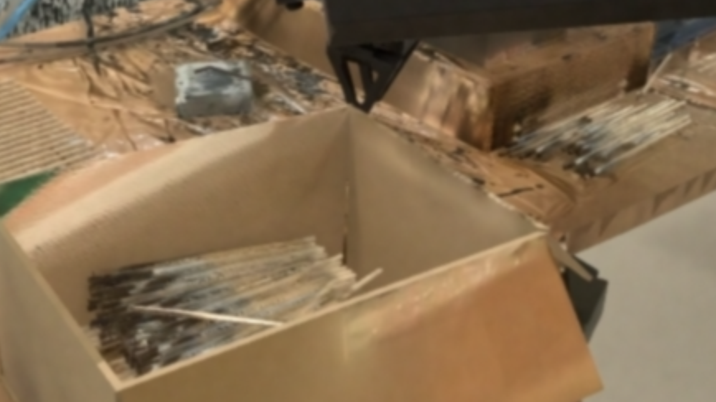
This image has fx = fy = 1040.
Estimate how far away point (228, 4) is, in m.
1.321
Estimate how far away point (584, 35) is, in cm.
109.5
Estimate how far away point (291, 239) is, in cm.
79.2
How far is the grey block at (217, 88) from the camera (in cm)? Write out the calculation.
Real size ≈ 8.2 cm
Edge pixels: (174, 91), (252, 86)
Apparent size = √((252 - 174)² + (91 - 86)²) = 78 px
Distance = focal length × real size / apparent size = 1040 × 8.2 / 78 = 109.3 cm
